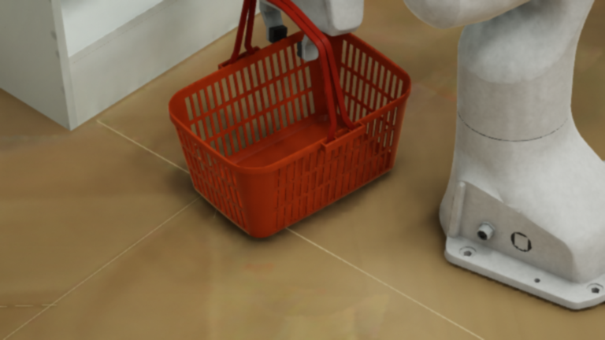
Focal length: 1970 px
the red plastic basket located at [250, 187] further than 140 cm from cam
Yes.

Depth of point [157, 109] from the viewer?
Around 217 cm.

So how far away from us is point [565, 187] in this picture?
Around 189 cm.

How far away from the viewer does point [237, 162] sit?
Around 209 cm.

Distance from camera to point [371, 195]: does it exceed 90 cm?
Yes.

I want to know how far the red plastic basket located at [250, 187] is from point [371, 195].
Around 17 cm.

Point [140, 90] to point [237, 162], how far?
Around 18 cm.

